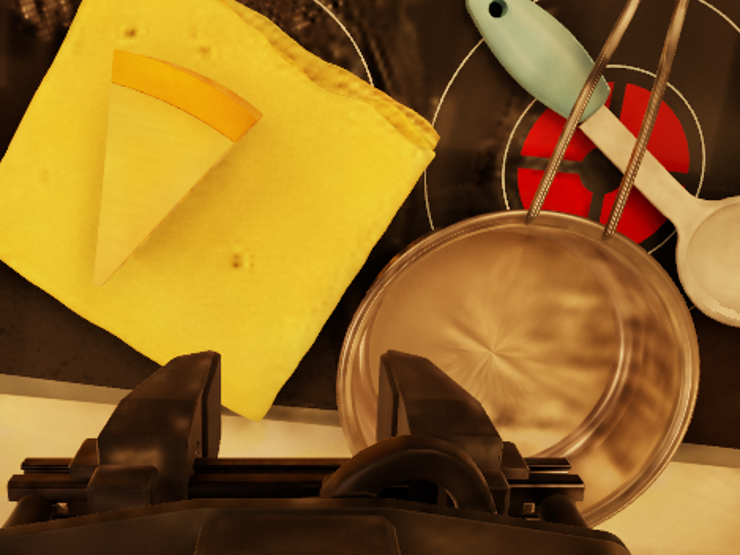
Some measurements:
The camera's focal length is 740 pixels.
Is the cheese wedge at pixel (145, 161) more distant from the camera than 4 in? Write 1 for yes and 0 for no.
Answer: 1
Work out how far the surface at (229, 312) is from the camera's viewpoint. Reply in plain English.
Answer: The surface at (229, 312) sits about 8.5 in away.
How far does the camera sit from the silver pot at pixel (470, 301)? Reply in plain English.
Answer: 9.1 in, roughly.
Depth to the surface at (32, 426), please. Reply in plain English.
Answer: The camera is 9.2 in from the surface at (32, 426).
